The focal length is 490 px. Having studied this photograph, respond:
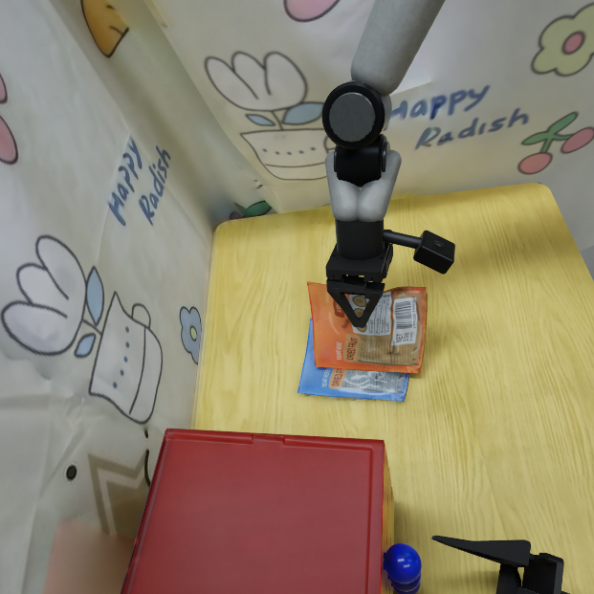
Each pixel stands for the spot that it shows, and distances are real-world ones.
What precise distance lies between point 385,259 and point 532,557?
0.335 metres

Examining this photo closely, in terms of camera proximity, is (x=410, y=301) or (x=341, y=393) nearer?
(x=410, y=301)

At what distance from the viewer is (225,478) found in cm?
43.2

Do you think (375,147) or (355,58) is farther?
(375,147)

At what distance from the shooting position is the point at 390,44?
45.3 centimetres

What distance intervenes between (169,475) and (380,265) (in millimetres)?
315

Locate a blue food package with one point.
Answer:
[364,380]

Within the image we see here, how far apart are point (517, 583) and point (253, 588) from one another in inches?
9.98

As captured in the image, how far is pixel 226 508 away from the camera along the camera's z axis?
0.416 m

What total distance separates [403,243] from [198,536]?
37.3cm

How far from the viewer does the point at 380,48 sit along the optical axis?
0.457 meters

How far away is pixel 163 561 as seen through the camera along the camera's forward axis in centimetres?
40.1

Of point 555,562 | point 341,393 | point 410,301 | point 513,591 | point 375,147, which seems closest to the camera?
point 555,562

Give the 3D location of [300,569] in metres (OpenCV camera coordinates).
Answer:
(0.003, 0.216, 0.377)

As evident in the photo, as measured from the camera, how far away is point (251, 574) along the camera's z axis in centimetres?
38.2

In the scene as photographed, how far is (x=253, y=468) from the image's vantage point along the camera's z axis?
0.433 m

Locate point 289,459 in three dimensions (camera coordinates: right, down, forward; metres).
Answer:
(-0.007, 0.146, 0.431)

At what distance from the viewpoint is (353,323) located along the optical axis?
627 millimetres
